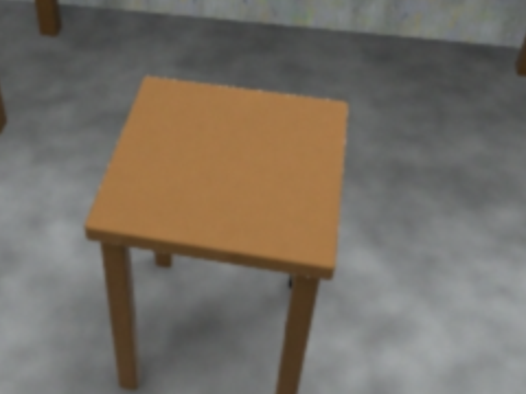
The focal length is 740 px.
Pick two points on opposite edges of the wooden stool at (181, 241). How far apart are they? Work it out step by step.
True size ≈ 31.8 cm
Edges: (85, 228), (335, 264)
Apparent size = √((335 - 85)² + (264 - 228)²) = 253 px
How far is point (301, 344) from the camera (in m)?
1.06
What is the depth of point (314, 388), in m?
1.26
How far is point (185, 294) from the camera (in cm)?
140.1
